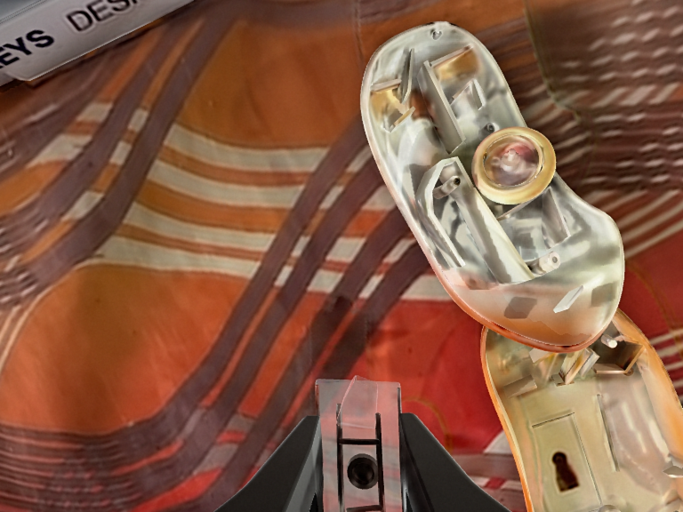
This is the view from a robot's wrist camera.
can u tell if the cream scroll wheel @ column 518, row 171 is left or right of gripper right
how far ahead of the gripper tips is the white mouse shell @ column 572, row 255 along its axis about 68 mm
Across and up/down, how far is the white mouse shell @ column 572, row 255 from where the TCP is pointing? right by 65 mm / up by 13 mm
how much further does the gripper need to advance to be level with the cream scroll wheel @ column 518, row 171 about 72 mm
Vertical offset of the cream scroll wheel @ column 518, row 171 w.r.t. gripper axis, tool frame. up by 39 mm
